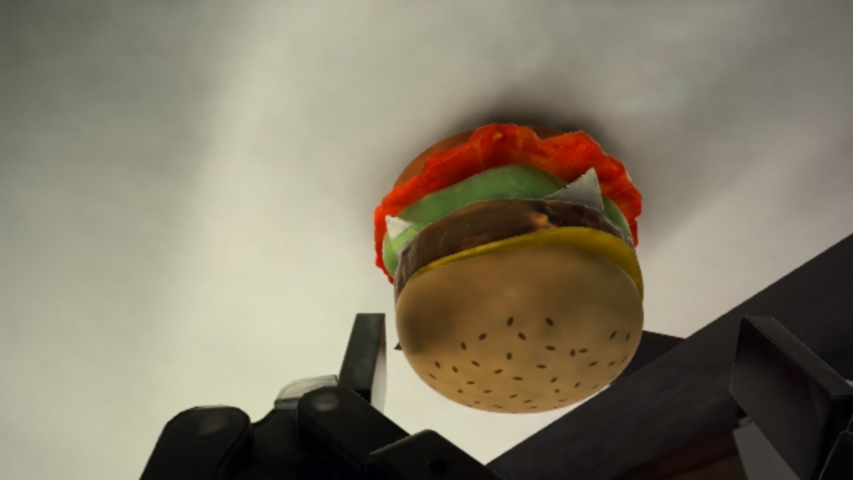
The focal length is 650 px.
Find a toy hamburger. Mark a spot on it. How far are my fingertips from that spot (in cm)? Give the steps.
Where the fingertips would meet: pixel (550, 327), depth ~ 17.2 cm
Toy hamburger: pixel (541, 320), depth ~ 14.5 cm
Ahead = object depth - fingertip depth = 14.5 - 17.2 = -2.7 cm
Right of the fingertips ~ -0.7 cm
Down from the fingertips ~ -0.5 cm
Total distance = sqrt(ahead**2 + right**2 + down**2) = sqrt((-2.7)**2 + (-0.7)**2 + (-0.5)**2) = 2.8 cm
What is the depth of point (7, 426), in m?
0.352
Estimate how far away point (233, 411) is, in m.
0.111
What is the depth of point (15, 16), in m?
0.149
